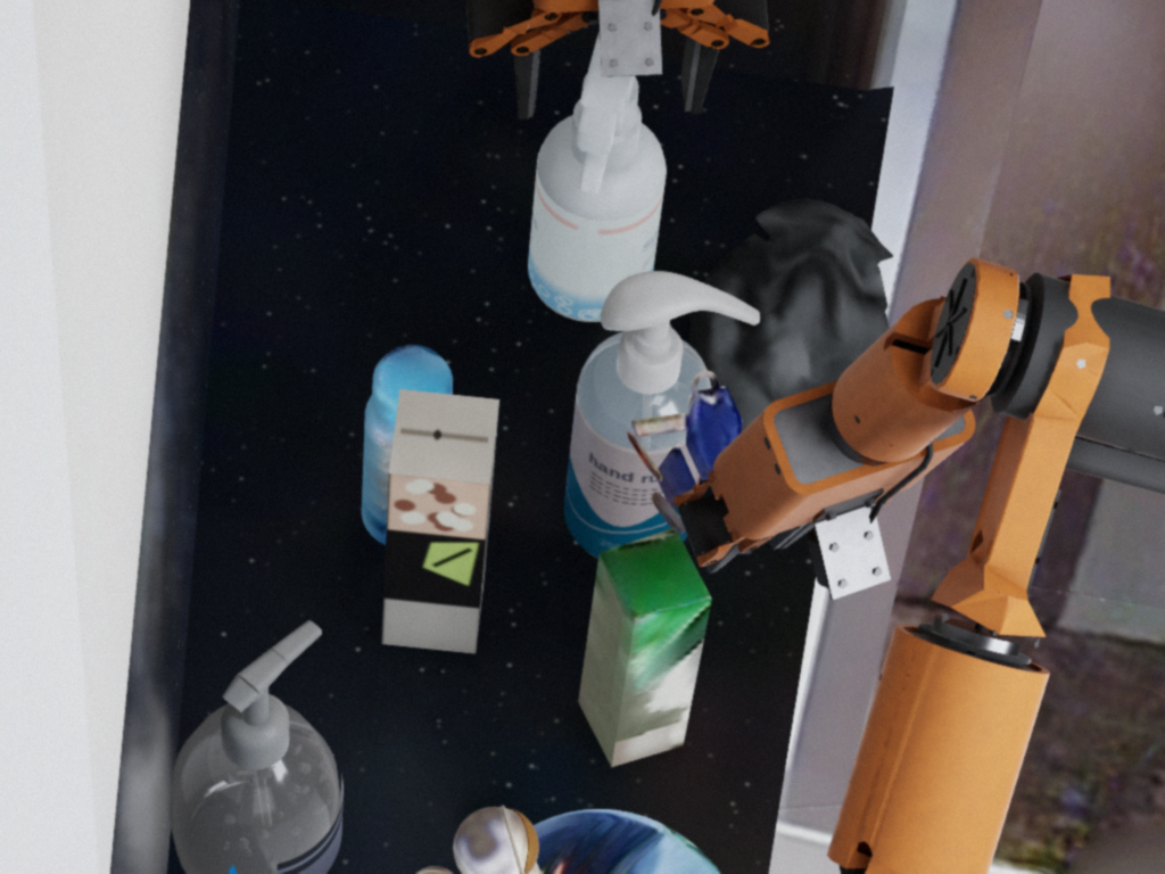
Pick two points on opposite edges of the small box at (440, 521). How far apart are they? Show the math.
Physical size ≈ 4.8 cm
Endpoints: (386, 517), (489, 525)
Size in the image = √((489 − 386)² + (525 − 517)²) = 103 px
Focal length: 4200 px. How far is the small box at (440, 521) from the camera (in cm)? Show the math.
Depth = focal length × physical size ÷ size in the image = 4200 × 4.8 ÷ 103 = 195.7 cm
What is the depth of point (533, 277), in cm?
217.6
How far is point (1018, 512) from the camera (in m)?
1.538
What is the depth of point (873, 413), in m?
1.608
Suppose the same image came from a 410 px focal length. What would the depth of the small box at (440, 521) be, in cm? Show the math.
Depth = focal length × physical size ÷ size in the image = 410 × 4.8 ÷ 103 = 19.1 cm
